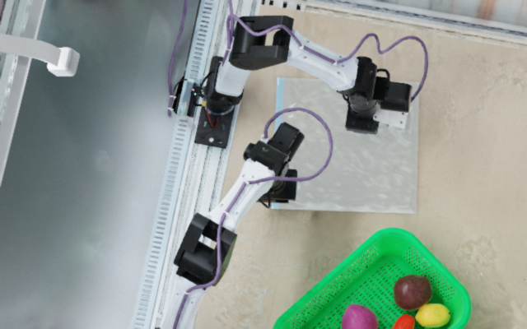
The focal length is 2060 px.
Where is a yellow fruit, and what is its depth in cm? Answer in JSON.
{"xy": [433, 319], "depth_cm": 418.9}
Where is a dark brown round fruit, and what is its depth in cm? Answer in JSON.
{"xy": [413, 284], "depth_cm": 418.8}
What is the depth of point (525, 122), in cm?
437.9
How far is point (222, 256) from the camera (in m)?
3.896
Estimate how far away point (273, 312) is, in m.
4.251
